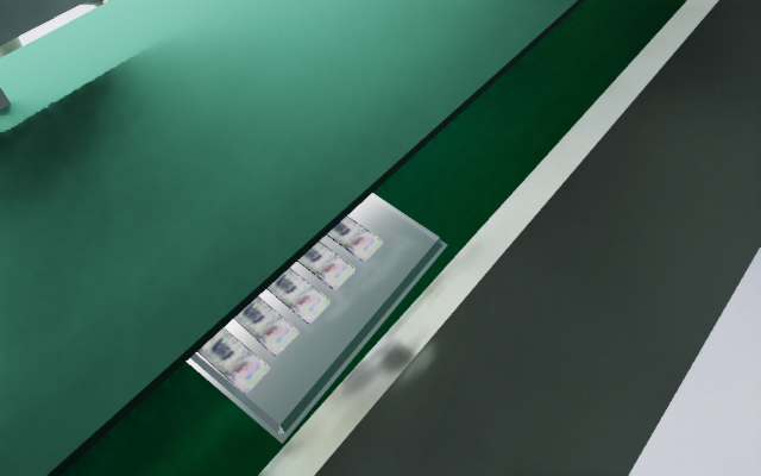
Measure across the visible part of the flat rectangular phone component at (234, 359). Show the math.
Physical span ~ 6.0 cm
Edge pixels: (222, 373), (246, 346)
Span in the image = sqrt((246 - 222)**2 + (373 - 346)**2) = 36 px
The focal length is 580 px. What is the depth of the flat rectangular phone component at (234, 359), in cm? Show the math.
Distance from the camera = focal length * physical span / span in the image = 580 * 6.0 / 36 = 96.7 cm
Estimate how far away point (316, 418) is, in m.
0.983
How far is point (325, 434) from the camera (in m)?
0.970
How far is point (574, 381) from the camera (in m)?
1.049
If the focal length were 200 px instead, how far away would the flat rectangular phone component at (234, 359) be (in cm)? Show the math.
Distance from the camera = focal length * physical span / span in the image = 200 * 6.0 / 36 = 33.3 cm
